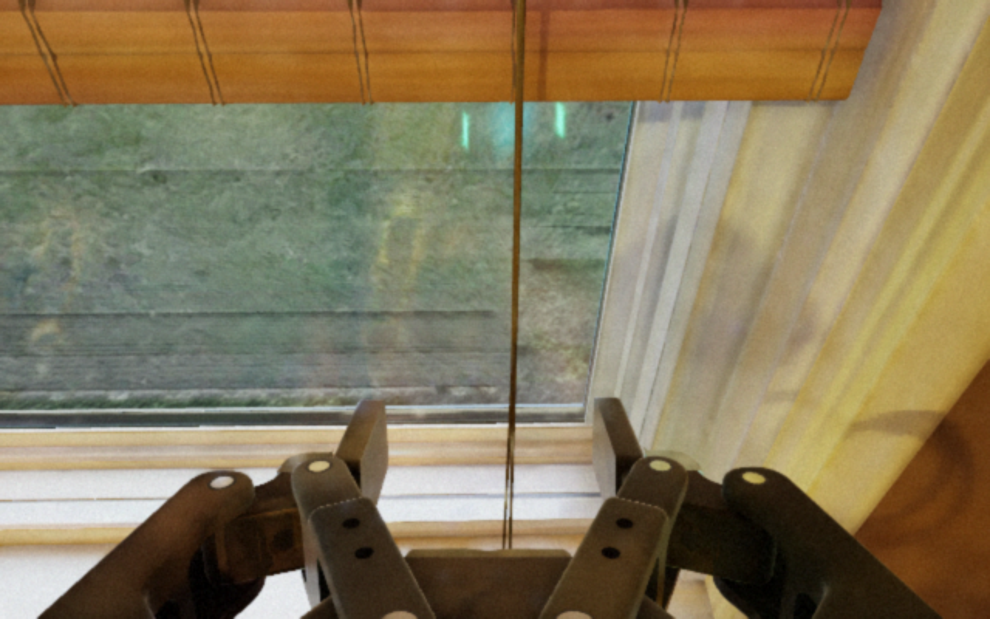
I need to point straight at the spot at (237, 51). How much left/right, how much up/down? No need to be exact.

I'd say 8 centimeters to the left and 11 centimeters up.

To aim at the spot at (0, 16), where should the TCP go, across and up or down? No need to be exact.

The move is 15 centimeters to the left and 12 centimeters up.

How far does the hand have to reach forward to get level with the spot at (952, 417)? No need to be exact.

The spot at (952, 417) is 9 centimeters ahead.

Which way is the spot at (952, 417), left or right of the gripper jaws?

The spot at (952, 417)? right.

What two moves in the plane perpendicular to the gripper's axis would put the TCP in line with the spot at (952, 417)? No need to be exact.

In the end effector's frame, pointing the fingers straight at the spot at (952, 417) calls for a shift of 20 centimeters to the right and 4 centimeters down.

